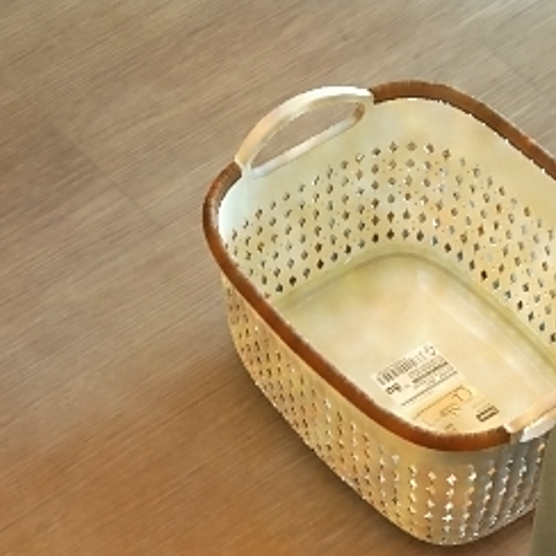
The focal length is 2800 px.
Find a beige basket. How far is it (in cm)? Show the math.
Pixel: (445, 461)
Edges: (298, 432), (539, 143)
Size in the image = √((539 - 298)² + (432 - 143)²) = 376 px
True size ≈ 25.4 cm
Distance = focal length · true size / size in the image = 2800 · 25.4 / 376 = 189.1 cm
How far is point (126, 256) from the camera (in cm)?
201.4
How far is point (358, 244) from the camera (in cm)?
203.3
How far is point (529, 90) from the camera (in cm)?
213.1
